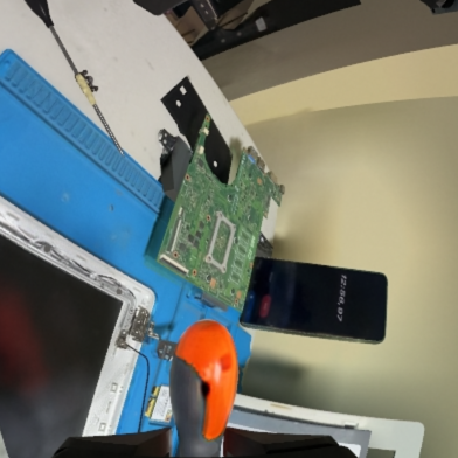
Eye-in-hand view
> How far left or right, up or down, and forward or back must the fingertips move to reach the phone? In inches, please.
4.9 inches to the right, then 1.9 inches up, then 7.5 inches forward
> how far forward along the gripper's pointing direction is the green motherboard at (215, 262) relative to the finger tips
In inches, please.
approximately 5.3 inches
> Gripper vs the green motherboard in the camera picture: move up or move down to point straight at it?
up
> How much do the fingers need to go left or right to get in line with the green motherboard? In inches, please.
0.6 inches to the right
